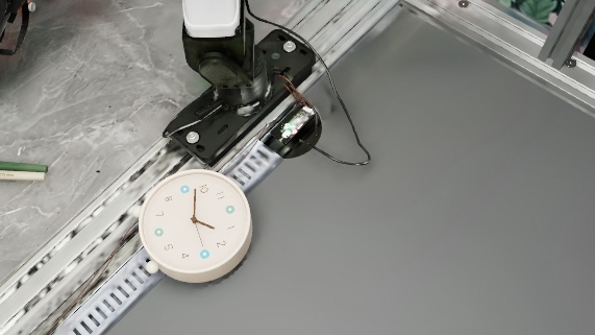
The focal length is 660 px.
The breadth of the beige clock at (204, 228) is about 0.12 m.
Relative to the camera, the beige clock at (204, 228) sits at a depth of 0.72 m.
